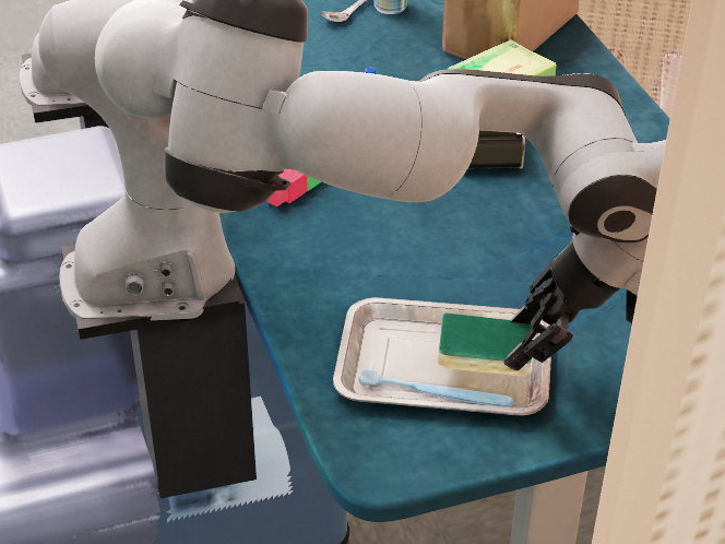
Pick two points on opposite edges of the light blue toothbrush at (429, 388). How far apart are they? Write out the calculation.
True size ≈ 18.6 cm
Opposite edges: (358, 375), (512, 403)
Size in pixels = √((512 − 358)² + (403 − 375)²) = 157 px
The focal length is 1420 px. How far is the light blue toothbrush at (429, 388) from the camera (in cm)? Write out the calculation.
Depth = focal length × true size ÷ size in pixels = 1420 × 18.6 ÷ 157 = 168.2 cm
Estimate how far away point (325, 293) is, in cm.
183.1
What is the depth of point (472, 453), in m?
1.628
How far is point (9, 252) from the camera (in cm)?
192.5
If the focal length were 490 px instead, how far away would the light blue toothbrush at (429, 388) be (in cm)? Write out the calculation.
Depth = focal length × true size ÷ size in pixels = 490 × 18.6 ÷ 157 = 58.1 cm
